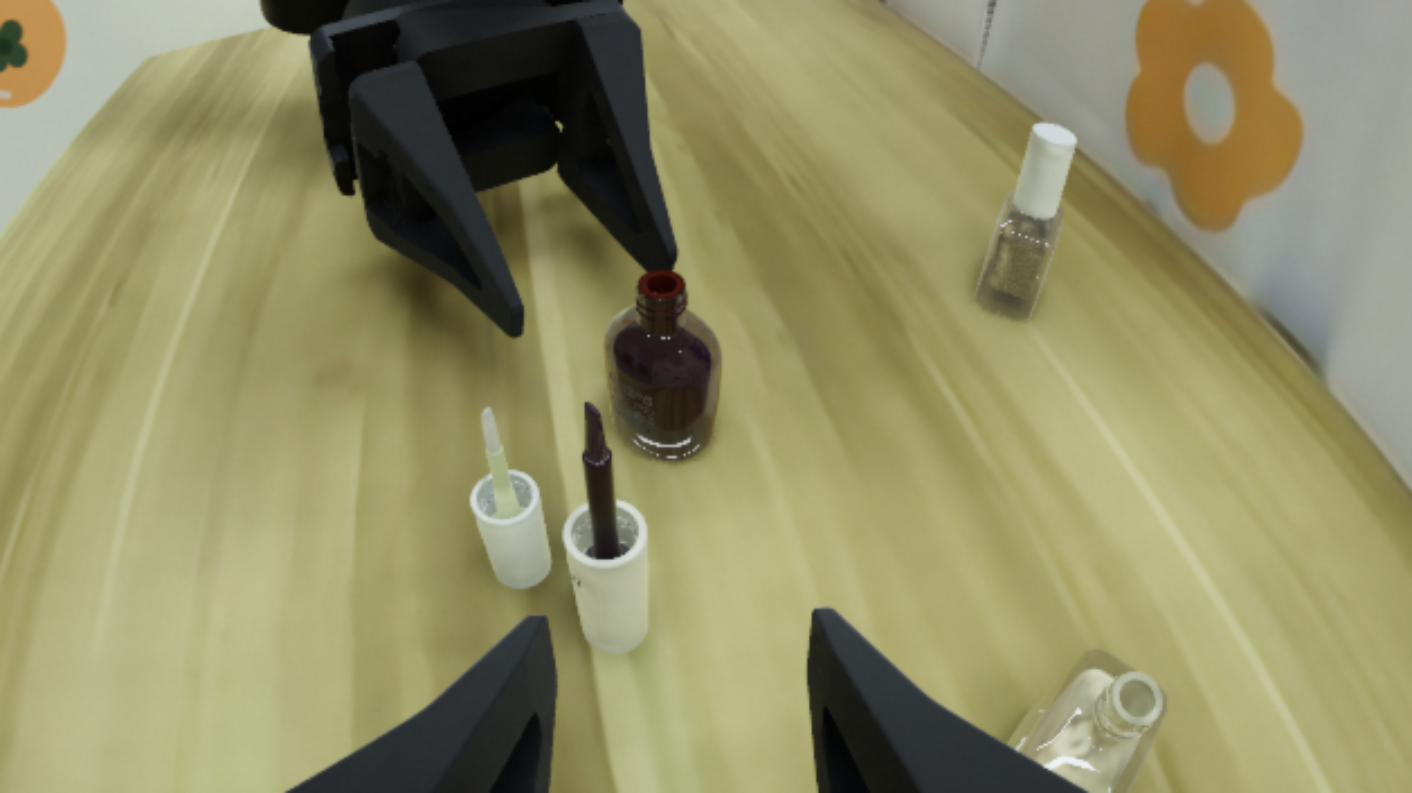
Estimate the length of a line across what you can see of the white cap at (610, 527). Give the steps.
Actual span ≈ 1.7 cm
Opposite edges: (564, 527), (647, 527)
Span in pixels = 647 − 564 = 83 px
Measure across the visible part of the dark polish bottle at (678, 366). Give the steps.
Actual span ≈ 3.1 cm
Opposite edges: (605, 366), (721, 366)
Span in pixels = 721 − 605 = 116 px
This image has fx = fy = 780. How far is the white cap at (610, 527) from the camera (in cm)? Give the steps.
Distance from the camera = focal length × actual span ÷ span in pixels = 780 × 1.7 ÷ 83 = 16.0 cm
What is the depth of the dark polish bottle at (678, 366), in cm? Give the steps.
Distance from the camera = focal length × actual span ÷ span in pixels = 780 × 3.1 ÷ 116 = 20.8 cm
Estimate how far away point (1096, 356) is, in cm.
24.7
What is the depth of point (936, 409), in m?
0.23
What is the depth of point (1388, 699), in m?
0.14
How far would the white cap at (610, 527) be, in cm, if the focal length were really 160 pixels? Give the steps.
Distance from the camera = focal length × actual span ÷ span in pixels = 160 × 1.7 ÷ 83 = 3.3 cm
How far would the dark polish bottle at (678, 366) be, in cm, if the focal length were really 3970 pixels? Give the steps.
Distance from the camera = focal length × actual span ÷ span in pixels = 3970 × 3.1 ÷ 116 = 106.1 cm
